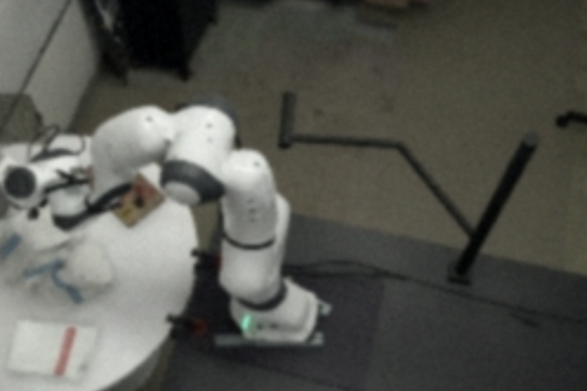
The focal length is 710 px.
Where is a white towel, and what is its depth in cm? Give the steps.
Pixel: (57, 272)
Opposite edges: (40, 287), (103, 255)
Size in pixels = √((103 − 40)² + (287 − 255)²) = 71 px
True size ≈ 20.5 cm
Distance = focal length × true size / size in pixels = 710 × 20.5 / 71 = 205.0 cm
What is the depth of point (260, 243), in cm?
144.2
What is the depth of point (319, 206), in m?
3.01
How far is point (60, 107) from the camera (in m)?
3.08
